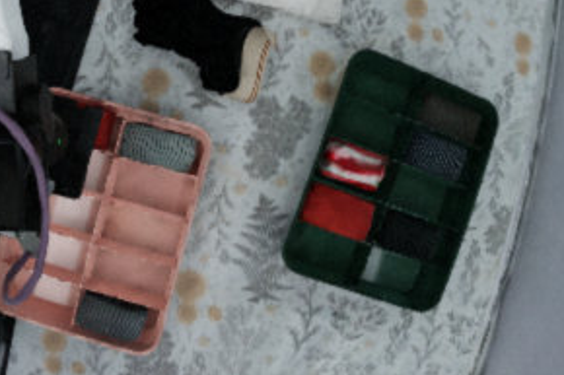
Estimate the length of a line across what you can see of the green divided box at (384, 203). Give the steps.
Physical size: about 31.8 cm
Edges: (353, 291), (430, 74)
Apparent size = sqrt((430 - 353)^2 + (291 - 74)^2) = 230 px
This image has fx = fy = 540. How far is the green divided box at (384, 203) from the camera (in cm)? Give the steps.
Distance from the camera = focal length * physical size / apparent size = 540 * 31.8 / 230 = 74.7 cm
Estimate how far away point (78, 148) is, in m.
0.559
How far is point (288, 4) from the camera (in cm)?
75.7
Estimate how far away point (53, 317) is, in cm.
67.8
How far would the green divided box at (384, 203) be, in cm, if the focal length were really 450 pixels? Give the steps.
Distance from the camera = focal length * physical size / apparent size = 450 * 31.8 / 230 = 62.2 cm
